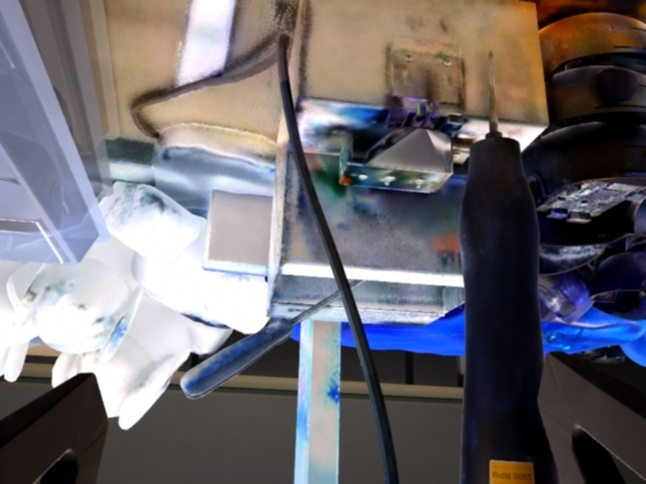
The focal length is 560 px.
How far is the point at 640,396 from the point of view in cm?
8.6

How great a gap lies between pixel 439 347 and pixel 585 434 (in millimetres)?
840

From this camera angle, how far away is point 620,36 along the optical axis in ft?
0.929

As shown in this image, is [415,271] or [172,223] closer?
[415,271]

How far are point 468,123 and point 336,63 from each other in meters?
0.071

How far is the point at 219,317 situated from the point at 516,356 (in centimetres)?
34.8

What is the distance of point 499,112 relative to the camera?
0.894ft

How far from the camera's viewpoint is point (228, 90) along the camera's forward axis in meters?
0.393

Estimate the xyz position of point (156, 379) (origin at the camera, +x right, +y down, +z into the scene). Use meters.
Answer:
(-0.159, 0.131, 0.535)

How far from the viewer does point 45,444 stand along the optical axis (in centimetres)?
9.0

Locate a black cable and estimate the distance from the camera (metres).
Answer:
(363, 356), 0.217 metres

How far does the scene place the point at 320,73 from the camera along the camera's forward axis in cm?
26.4

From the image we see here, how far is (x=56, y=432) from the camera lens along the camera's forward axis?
0.093 meters

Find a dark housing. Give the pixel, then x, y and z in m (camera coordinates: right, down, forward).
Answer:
[623, 278], at (0.291, 0.035, 0.543)

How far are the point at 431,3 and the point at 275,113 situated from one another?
16.2cm

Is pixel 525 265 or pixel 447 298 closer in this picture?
pixel 525 265

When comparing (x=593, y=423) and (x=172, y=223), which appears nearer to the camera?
(x=593, y=423)

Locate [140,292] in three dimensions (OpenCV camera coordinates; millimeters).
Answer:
(-171, 48, 526)

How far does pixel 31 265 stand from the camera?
0.532 metres
